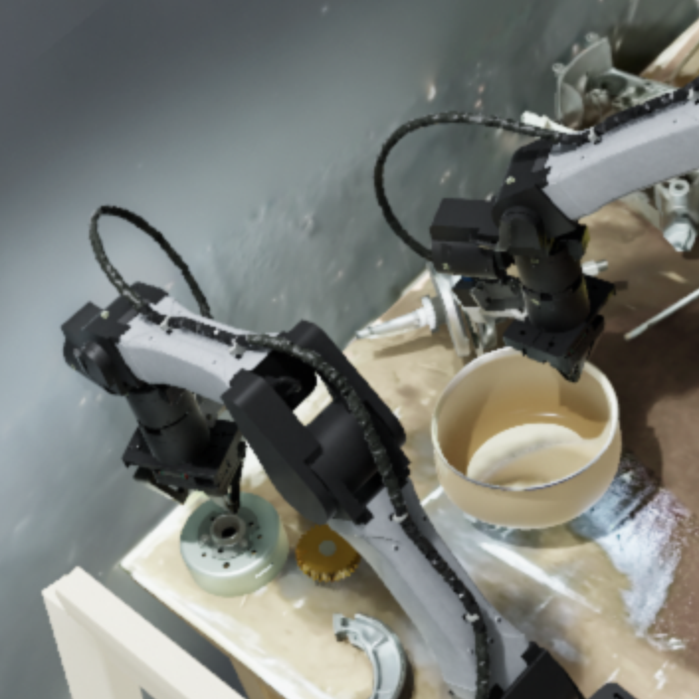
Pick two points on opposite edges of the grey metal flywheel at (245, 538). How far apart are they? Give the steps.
Real size ≈ 10.4 cm
Edge pixels: (186, 568), (280, 521)
Size in pixels = √((280 − 186)² + (568 − 521)²) = 105 px
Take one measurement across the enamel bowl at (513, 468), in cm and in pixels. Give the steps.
Real size ≈ 18.4 cm
Edge pixels: (432, 437), (621, 437)
Size in pixels = 621 − 432 = 189 px
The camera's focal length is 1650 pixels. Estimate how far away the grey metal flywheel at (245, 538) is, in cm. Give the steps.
Depth = focal length × real size ÷ size in pixels = 1650 × 10.4 ÷ 105 = 163.4 cm
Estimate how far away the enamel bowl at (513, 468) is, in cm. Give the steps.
Depth = focal length × real size ÷ size in pixels = 1650 × 18.4 ÷ 189 = 160.6 cm
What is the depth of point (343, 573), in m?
1.589
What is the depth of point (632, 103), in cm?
186.5
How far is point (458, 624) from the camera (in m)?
1.268
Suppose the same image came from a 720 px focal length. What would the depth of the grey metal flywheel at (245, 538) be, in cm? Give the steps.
Depth = focal length × real size ÷ size in pixels = 720 × 10.4 ÷ 105 = 71.3 cm
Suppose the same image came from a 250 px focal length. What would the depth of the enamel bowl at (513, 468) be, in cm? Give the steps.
Depth = focal length × real size ÷ size in pixels = 250 × 18.4 ÷ 189 = 24.3 cm
